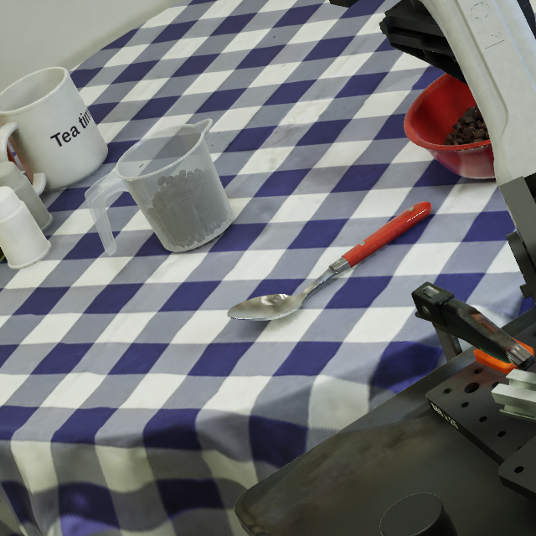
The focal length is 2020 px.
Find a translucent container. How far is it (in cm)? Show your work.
Location: (170, 178)
Edge pixels: (144, 138), (169, 250)
Apparent size = sqrt((169 - 144)**2 + (250 - 138)**2) = 115 px
Actual size ~ 10.3 cm
Distance from the camera = focal length * actual size / apparent size = 2020 * 10.3 / 115 = 180.9 cm
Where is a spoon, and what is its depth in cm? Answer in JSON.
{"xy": [388, 232], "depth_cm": 161.7}
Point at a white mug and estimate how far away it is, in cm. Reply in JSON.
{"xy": [47, 109], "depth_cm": 194.4}
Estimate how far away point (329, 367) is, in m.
1.502
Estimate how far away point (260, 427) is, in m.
1.509
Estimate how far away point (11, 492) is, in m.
1.653
